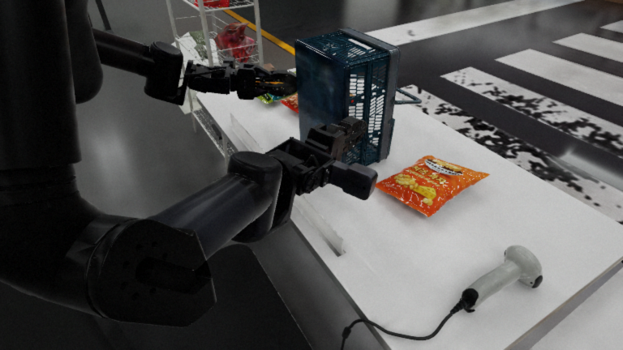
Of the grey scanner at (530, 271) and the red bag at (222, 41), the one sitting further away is the red bag.
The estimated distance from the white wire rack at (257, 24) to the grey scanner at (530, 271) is 1527 mm.
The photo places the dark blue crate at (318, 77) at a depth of 818 mm.
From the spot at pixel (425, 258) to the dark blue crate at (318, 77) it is 454 mm.
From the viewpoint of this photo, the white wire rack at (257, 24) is 1691 mm away.
